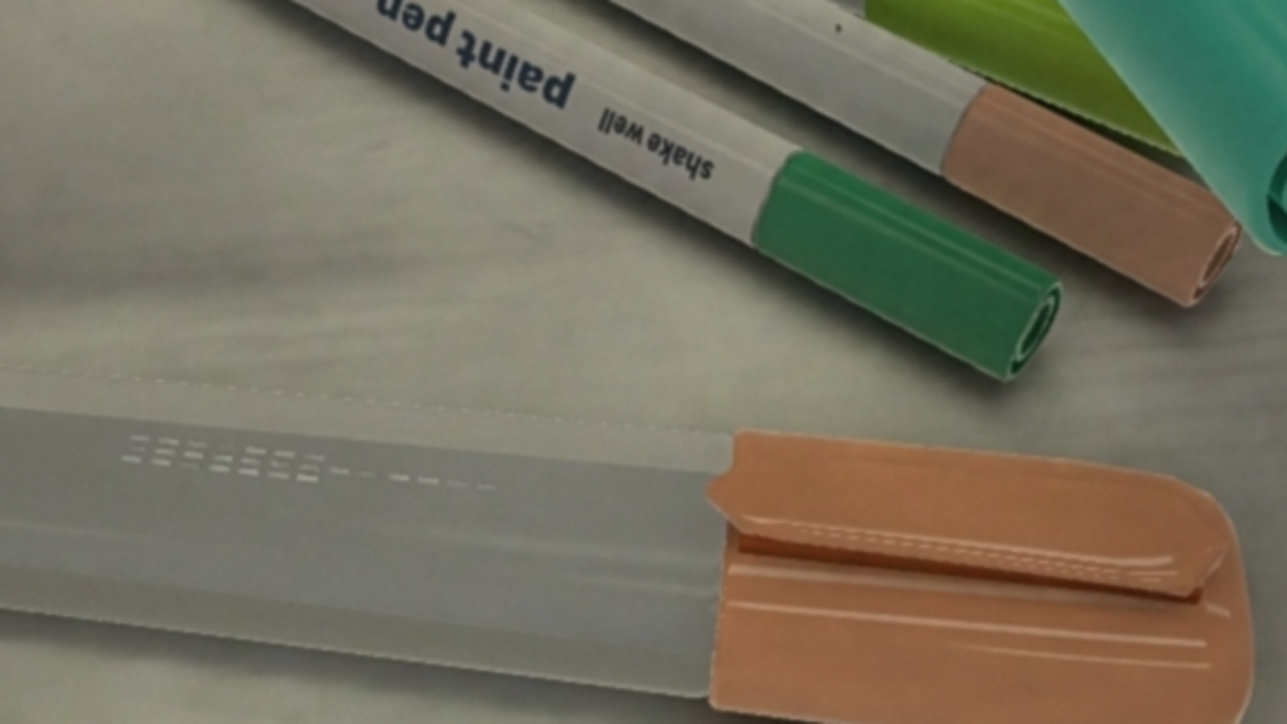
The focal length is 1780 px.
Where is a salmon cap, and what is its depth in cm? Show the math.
Location: (1091, 193)
Endpoints: (961, 123), (1226, 263)
Size in the image = √((1226 - 961)² + (263 - 123)²) = 300 px
Actual size ≈ 3.2 cm
Depth = focal length · actual size / size in the image = 1780 · 3.2 / 300 = 19.0 cm
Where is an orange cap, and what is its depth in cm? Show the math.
Location: (1075, 559)
Endpoints: (721, 574), (1250, 624)
Size in the image = √((1250 - 721)² + (624 - 574)²) = 531 px
Actual size ≈ 4.3 cm
Depth = focal length · actual size / size in the image = 1780 · 4.3 / 531 = 14.4 cm
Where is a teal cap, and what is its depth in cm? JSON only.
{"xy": [1276, 72], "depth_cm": 7.9}
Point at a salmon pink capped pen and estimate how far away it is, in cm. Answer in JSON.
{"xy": [894, 101], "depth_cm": 20.3}
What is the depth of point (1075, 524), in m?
0.147
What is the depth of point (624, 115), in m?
0.197
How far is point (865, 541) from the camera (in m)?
0.146
